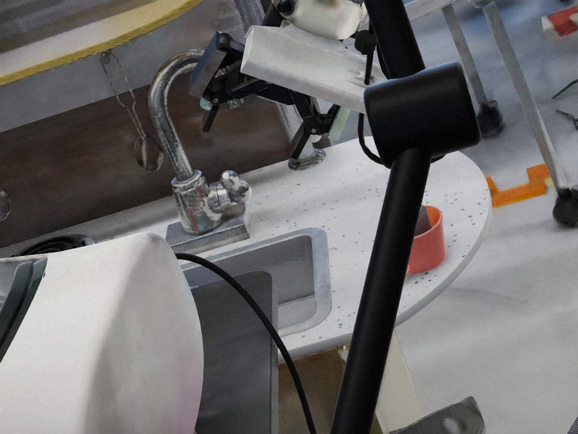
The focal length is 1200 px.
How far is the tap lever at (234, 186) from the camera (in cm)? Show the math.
True size ≈ 3.3 cm
Endpoints: (217, 193), (247, 181)
Size in the image = √((247 - 217)² + (193 - 181)²) = 32 px
Distance from the camera = focal length × true size / size in the image = 1200 × 3.3 / 32 = 123.8 cm
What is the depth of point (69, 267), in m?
0.609
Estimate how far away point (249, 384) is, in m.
0.759
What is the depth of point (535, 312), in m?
1.937
